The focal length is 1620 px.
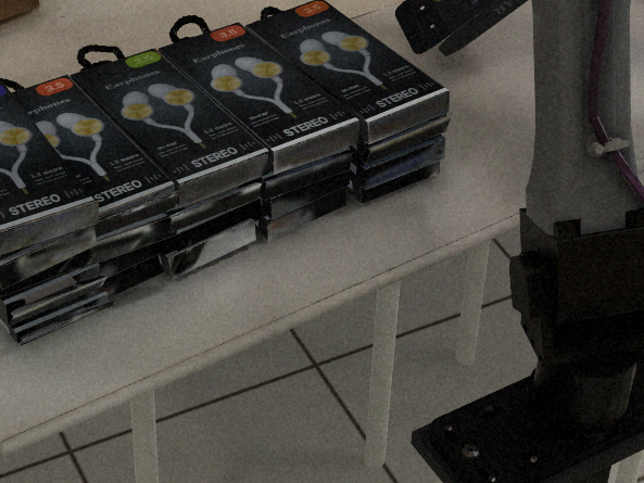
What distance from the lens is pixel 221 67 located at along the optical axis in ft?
3.953

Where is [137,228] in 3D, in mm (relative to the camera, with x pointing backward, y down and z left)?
(-1097, -9, 125)

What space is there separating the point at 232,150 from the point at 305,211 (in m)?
0.090

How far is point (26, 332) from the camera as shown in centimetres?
109.6

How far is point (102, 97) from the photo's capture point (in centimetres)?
117.6

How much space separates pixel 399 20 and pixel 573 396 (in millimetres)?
418

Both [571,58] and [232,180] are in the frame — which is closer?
[571,58]

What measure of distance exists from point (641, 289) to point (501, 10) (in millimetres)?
353

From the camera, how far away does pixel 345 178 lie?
1.191 metres

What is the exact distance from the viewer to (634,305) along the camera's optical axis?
1018mm

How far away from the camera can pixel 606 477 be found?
112.6cm

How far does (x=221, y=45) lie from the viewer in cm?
123.1

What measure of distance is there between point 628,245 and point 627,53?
0.391 ft

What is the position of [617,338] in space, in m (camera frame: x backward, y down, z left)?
(-1.030, 0.060, -0.185)

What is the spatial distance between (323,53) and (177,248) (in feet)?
0.648

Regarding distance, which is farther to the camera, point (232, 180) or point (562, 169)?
point (232, 180)

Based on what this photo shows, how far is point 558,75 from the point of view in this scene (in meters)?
0.958

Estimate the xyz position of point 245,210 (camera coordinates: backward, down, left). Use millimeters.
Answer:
(-1151, -22, 54)

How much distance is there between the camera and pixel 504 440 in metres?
1.060

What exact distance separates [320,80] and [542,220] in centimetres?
25.4
